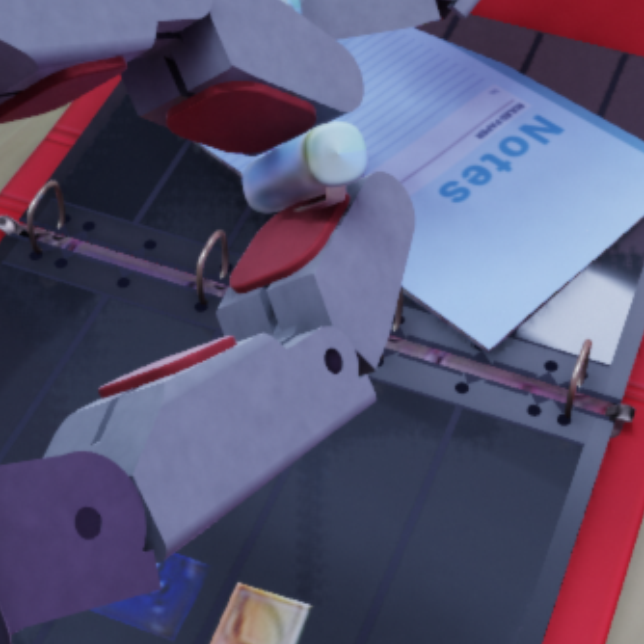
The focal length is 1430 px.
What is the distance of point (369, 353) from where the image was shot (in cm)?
32.9

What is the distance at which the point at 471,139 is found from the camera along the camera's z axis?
26.20 inches

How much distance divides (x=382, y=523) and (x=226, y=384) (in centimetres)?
26.0

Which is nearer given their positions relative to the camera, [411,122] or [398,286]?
[398,286]

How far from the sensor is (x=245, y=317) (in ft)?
1.112

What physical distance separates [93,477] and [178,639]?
26.4cm

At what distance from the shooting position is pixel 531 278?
60.8cm

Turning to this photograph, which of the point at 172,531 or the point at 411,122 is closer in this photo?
the point at 172,531

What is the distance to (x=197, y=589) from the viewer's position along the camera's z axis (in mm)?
527

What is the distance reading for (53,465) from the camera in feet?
0.849

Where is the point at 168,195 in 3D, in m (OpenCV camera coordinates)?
(-0.070, -0.058, 0.651)

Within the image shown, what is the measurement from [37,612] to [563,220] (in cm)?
42.4

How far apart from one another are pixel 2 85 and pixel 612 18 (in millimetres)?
507

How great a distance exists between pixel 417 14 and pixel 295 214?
19.1cm

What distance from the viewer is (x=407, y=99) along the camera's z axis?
68.4 centimetres

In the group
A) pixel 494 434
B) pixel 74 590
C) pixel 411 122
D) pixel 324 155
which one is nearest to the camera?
pixel 74 590

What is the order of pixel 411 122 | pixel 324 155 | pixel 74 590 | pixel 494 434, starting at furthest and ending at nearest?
pixel 411 122 > pixel 494 434 > pixel 324 155 > pixel 74 590

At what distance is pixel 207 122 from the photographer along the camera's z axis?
13.42 inches

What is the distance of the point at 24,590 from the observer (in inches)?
9.78

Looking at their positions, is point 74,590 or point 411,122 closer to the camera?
point 74,590

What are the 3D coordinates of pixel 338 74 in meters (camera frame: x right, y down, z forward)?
(0.004, -0.061, 0.346)

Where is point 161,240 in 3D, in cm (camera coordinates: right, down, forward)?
(-7.1, -3.6, 63.5)

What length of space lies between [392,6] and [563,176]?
0.167 meters
